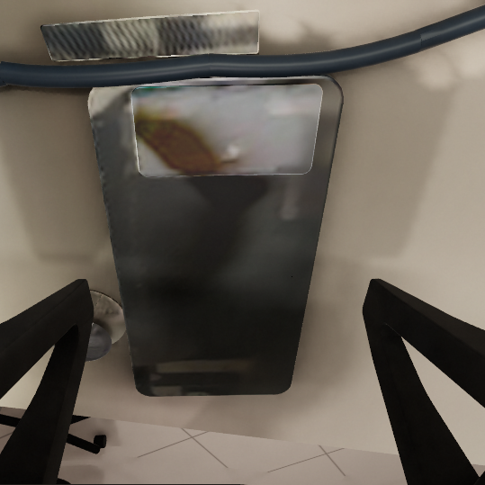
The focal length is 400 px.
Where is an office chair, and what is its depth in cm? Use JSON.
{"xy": [100, 444], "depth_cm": 158.6}
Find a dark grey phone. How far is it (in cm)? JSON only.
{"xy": [193, 248], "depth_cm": 14.3}
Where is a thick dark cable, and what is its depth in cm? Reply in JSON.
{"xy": [71, 78], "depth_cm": 10.8}
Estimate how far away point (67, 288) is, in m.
0.114
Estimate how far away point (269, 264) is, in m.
0.148
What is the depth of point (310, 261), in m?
0.147
